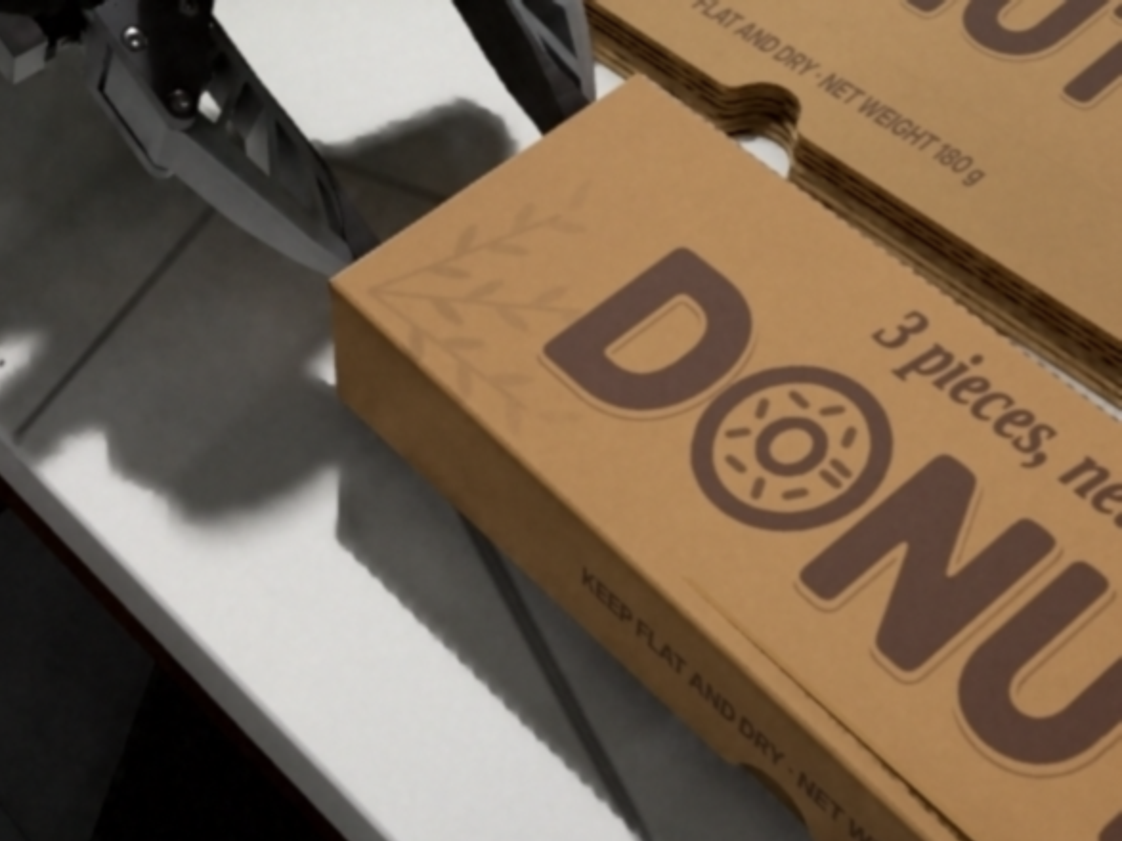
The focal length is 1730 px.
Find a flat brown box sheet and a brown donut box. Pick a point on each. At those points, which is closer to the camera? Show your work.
Flat brown box sheet: at (962, 289), depth ~ 42.8 cm
Brown donut box: at (685, 377), depth ~ 36.1 cm
Depths: 36.1 < 42.8
Closer to the camera: brown donut box
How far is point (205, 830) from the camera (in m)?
1.195
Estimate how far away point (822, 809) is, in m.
0.335
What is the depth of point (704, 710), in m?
0.352
